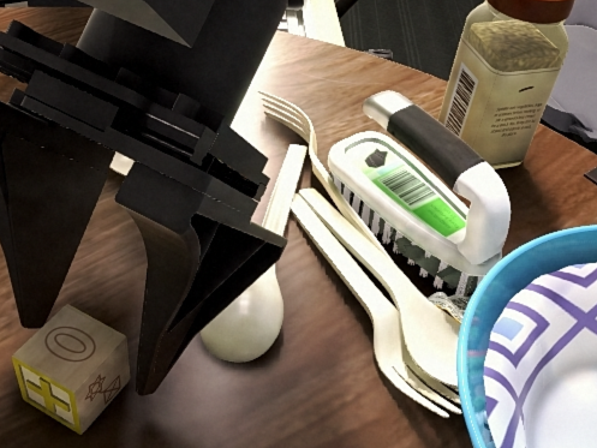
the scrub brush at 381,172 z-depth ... 37 cm
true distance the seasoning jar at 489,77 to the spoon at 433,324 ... 14 cm
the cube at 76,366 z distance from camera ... 26 cm
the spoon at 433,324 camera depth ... 32 cm
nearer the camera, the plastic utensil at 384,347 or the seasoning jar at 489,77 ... the plastic utensil
